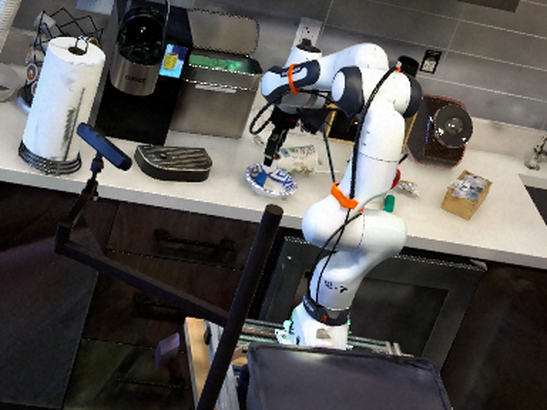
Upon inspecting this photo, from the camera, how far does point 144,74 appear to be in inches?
156.05

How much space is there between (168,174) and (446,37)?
1.051m

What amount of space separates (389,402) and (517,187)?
1.424 metres

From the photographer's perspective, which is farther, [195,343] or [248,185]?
[248,185]

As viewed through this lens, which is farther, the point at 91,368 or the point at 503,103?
the point at 503,103

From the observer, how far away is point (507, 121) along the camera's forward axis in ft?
15.703

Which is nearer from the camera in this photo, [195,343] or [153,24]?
[195,343]

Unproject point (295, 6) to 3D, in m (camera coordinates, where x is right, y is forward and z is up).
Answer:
(0.065, 4.453, 0.582)

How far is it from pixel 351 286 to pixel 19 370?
3.733ft

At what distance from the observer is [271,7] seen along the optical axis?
14.579 feet

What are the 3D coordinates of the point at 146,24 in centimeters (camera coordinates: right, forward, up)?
(-33.5, 400.0, 47.4)

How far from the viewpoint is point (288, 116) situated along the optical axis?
4.022 metres

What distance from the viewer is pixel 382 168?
3.486 meters

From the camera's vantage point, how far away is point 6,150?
3.969 metres

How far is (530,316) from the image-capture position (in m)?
4.439

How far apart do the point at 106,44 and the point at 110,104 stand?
0.624 feet

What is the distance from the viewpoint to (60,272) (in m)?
4.099
